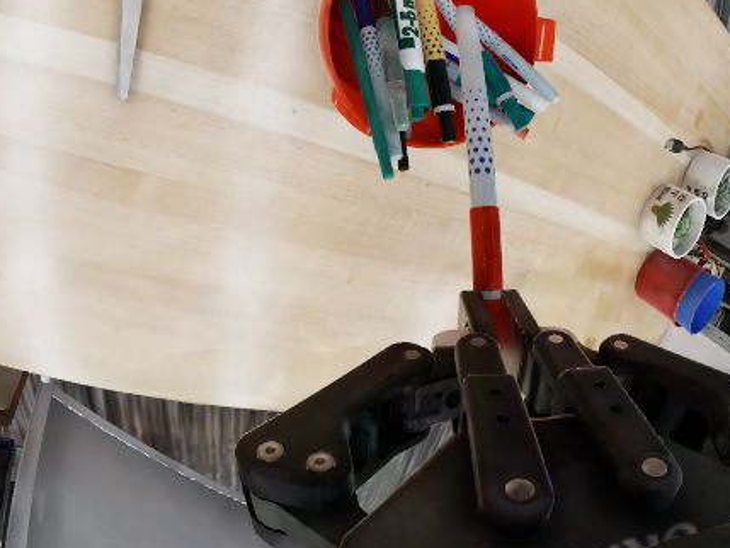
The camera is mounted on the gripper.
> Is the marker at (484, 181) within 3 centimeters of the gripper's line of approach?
nope
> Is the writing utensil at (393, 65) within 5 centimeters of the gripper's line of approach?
nope
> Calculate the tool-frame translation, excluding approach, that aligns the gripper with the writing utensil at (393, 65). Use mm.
36 millimeters to the left and 95 millimeters up
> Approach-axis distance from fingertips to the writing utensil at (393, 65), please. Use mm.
104 millimeters
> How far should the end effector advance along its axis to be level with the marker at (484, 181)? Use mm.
12 millimeters
